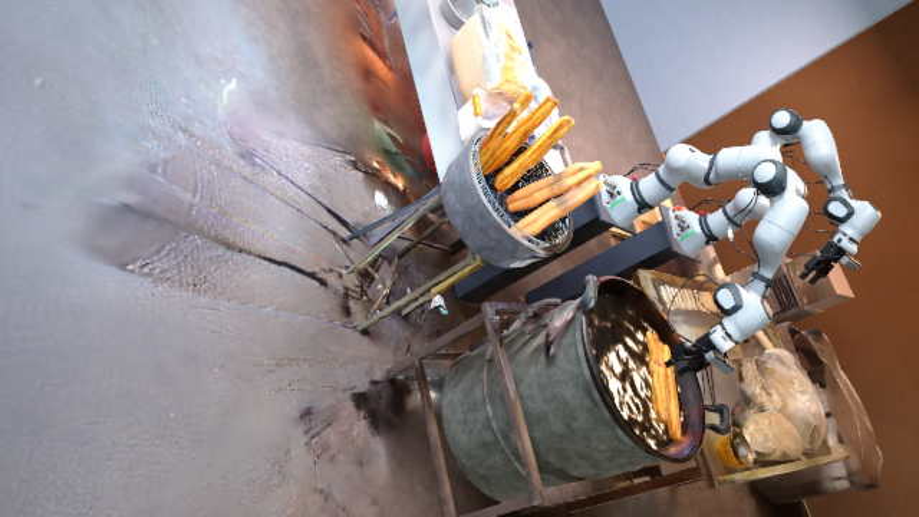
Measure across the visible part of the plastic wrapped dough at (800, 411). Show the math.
Actual size ≈ 45.4 cm
Opposite edges: (772, 349), (817, 447)
Size in pixels = √((817 - 772)² + (447 - 349)²) = 108 px
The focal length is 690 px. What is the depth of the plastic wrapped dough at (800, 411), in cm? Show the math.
Distance from the camera = focal length × actual size / size in pixels = 690 × 45.4 / 108 = 290.1 cm
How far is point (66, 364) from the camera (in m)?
1.881
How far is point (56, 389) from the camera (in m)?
1.836
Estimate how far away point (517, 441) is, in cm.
210.0
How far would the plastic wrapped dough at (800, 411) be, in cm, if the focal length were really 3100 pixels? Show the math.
Distance from the camera = focal length × actual size / size in pixels = 3100 × 45.4 / 108 = 1303.1 cm
